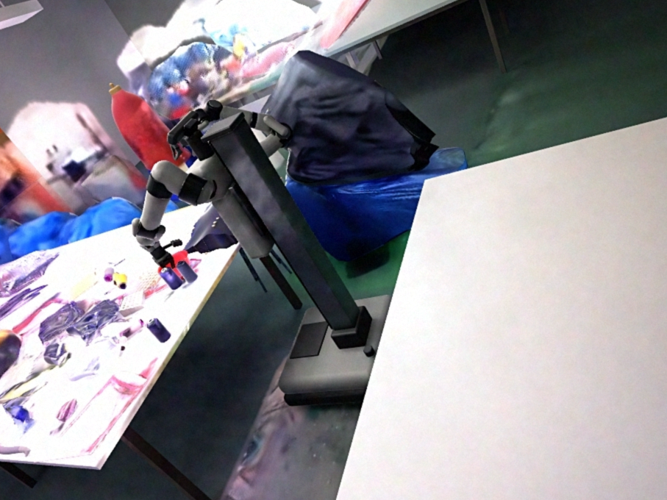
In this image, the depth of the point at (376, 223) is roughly 2.88 m.
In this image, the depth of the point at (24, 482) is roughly 2.64 m.
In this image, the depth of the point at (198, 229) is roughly 2.34 m.
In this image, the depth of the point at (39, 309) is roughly 2.63 m.
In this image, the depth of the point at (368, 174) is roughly 2.82 m.
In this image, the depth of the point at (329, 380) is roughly 2.02 m.
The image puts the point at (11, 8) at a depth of 2.02 m.
